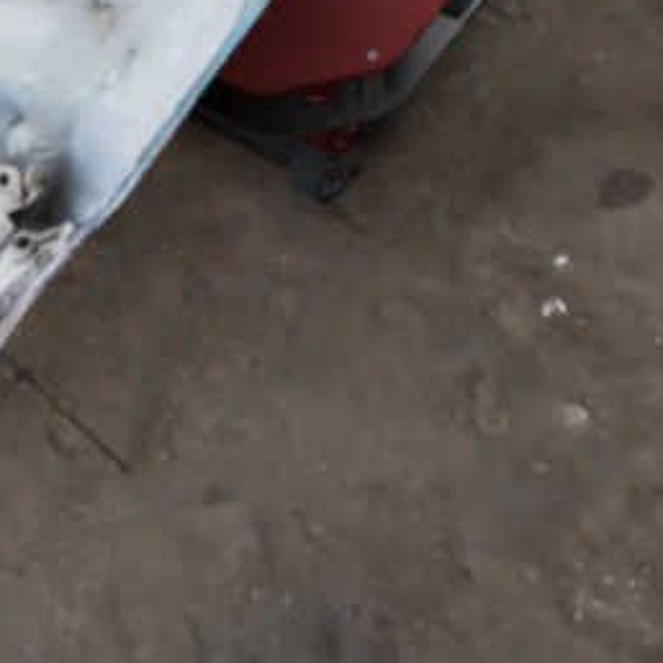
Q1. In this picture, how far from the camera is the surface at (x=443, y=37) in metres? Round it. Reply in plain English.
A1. It's about 1.4 meters away.

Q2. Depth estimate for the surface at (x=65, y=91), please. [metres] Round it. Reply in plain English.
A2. Close to 0.9 meters.

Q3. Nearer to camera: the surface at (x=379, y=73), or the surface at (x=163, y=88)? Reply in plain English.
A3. the surface at (x=163, y=88)

